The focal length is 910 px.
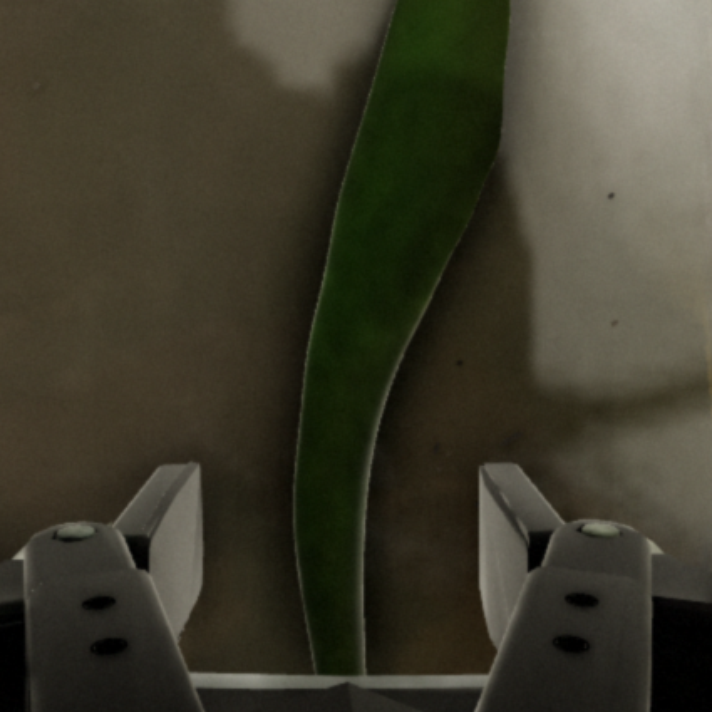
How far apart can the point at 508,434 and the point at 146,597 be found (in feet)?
0.30

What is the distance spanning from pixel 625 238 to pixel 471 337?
1.27 inches

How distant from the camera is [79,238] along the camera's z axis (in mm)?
161

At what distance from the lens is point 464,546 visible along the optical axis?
0.559 ft

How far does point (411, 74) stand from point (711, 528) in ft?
0.32

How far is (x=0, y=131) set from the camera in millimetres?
157

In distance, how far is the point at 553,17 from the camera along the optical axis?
0.15 meters

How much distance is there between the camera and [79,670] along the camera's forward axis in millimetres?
73

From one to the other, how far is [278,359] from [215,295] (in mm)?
16

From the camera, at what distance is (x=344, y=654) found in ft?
0.53

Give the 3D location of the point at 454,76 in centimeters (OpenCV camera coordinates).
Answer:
(1.6, -4.6, 14.7)

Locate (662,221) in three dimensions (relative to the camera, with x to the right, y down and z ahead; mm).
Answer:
(54, -24, 160)

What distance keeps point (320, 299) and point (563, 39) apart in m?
0.06

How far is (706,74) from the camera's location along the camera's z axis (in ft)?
0.51

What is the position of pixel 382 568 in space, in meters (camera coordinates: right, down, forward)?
(0.005, 0.038, 0.172)

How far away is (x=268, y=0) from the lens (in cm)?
15.3

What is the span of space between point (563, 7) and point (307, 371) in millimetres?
77

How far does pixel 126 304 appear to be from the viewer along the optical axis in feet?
0.54
